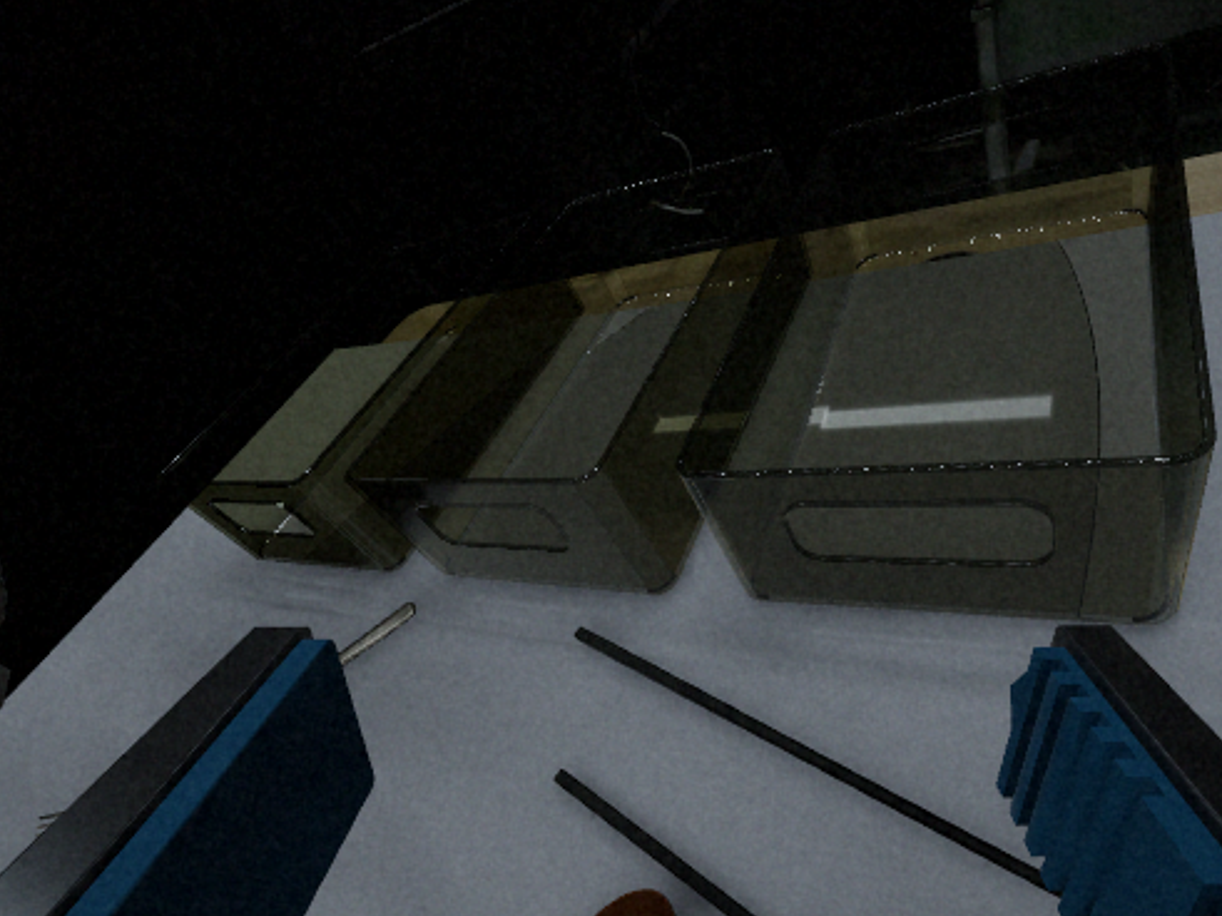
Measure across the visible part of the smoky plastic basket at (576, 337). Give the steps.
Real span ≈ 27.4 cm
Edges: (469, 577), (791, 189)
Apparent span = √((791 − 469)² + (577 − 189)²) = 504 px
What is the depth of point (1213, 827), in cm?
5.2
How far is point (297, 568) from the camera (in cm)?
44.8
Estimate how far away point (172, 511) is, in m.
1.30
